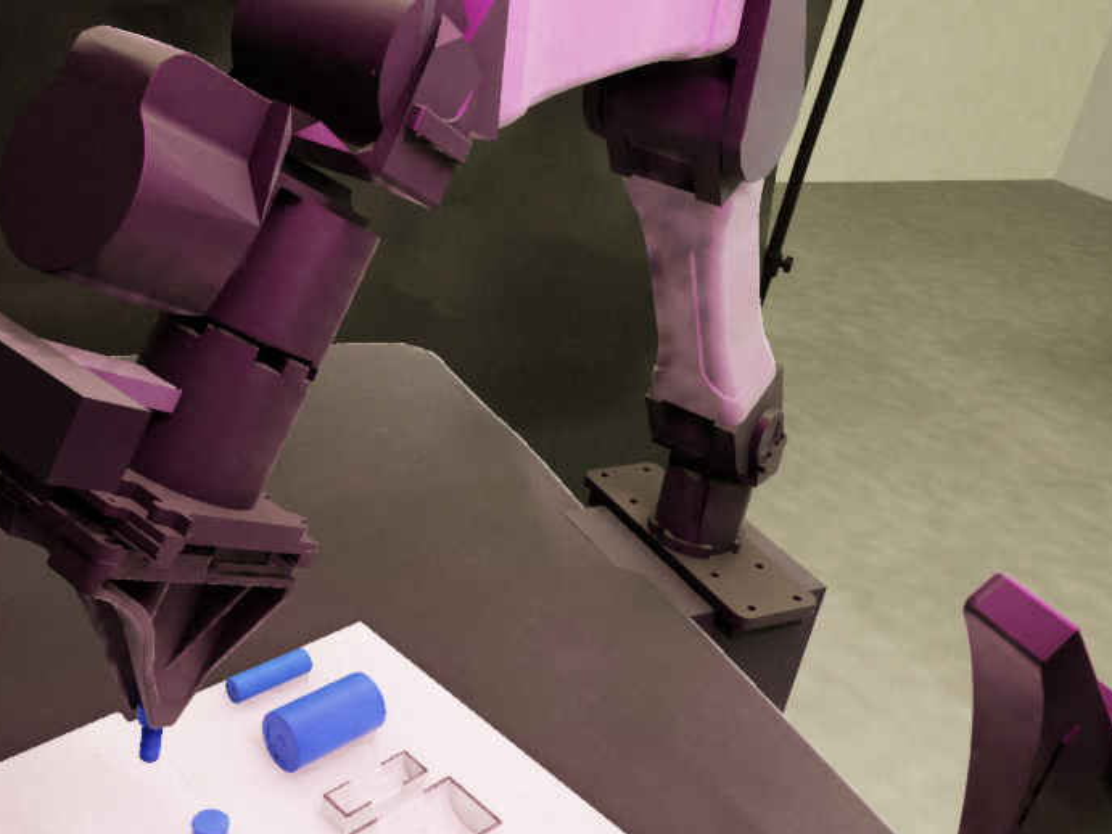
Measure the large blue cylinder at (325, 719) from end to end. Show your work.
True span ≈ 6.5 cm
Opposite edges: (267, 749), (381, 692)
Apparent span = sqrt((381 - 267)^2 + (749 - 692)^2) = 127 px
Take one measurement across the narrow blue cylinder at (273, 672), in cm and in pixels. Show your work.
True span ≈ 5.1 cm
Opposite edges: (226, 693), (310, 657)
Apparent span = sqrt((310 - 226)^2 + (693 - 657)^2) = 91 px
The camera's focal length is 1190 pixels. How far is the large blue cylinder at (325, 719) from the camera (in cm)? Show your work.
Distance = focal length * true span / apparent span = 1190 * 6.5 / 127 = 60.9 cm
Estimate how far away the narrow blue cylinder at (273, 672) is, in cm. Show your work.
Distance = focal length * true span / apparent span = 1190 * 5.1 / 91 = 66.7 cm
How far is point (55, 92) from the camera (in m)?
0.331
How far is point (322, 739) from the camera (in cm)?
60.5
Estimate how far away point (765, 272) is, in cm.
197.0
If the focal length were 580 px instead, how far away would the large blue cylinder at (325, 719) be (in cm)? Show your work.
Distance = focal length * true span / apparent span = 580 * 6.5 / 127 = 29.7 cm
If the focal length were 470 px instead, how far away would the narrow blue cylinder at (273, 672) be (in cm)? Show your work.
Distance = focal length * true span / apparent span = 470 * 5.1 / 91 = 26.3 cm
